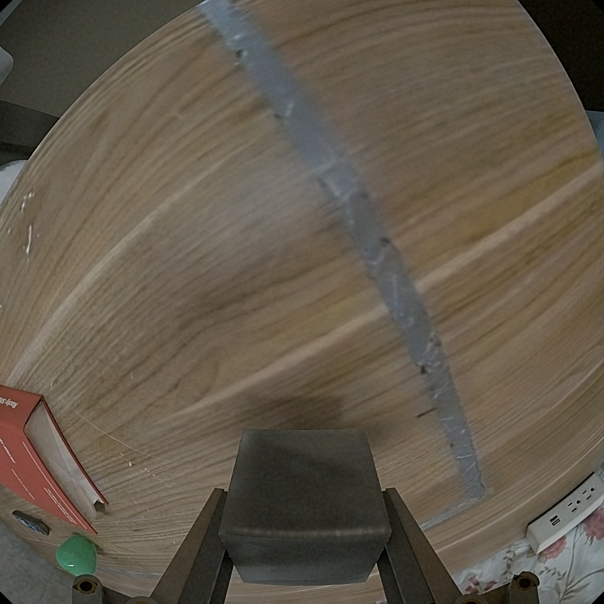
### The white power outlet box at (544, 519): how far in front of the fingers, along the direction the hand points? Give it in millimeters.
116 millimeters

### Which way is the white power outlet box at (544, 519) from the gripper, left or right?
right

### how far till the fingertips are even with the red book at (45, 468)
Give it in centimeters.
4.2 centimeters

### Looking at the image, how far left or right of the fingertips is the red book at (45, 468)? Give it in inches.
left by 9.0 inches

